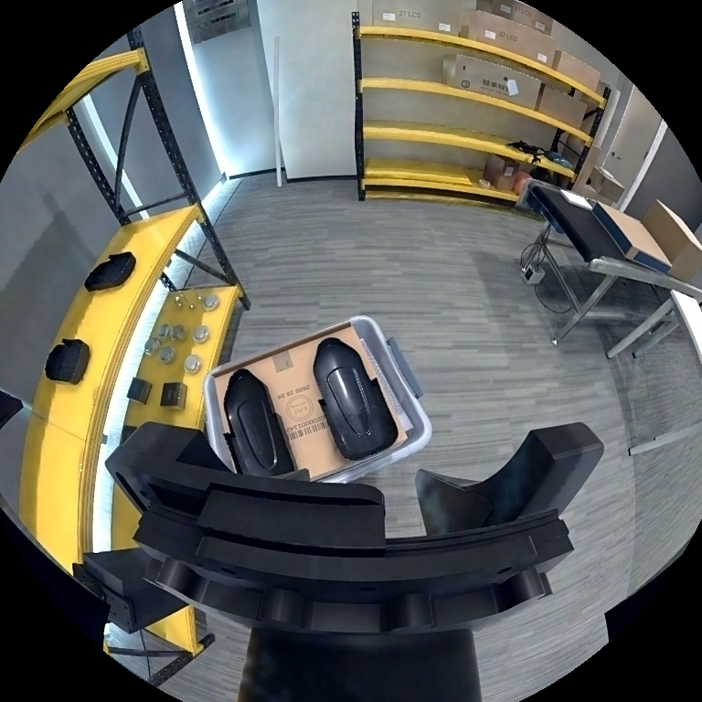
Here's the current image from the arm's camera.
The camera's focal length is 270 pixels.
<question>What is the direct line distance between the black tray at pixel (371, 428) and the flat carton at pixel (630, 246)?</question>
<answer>1481 millimetres</answer>
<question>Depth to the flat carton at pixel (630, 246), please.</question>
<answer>715 millimetres</answer>
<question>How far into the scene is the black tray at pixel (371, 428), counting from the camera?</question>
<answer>600 millimetres</answer>
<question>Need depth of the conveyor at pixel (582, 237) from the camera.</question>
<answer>809 millimetres</answer>
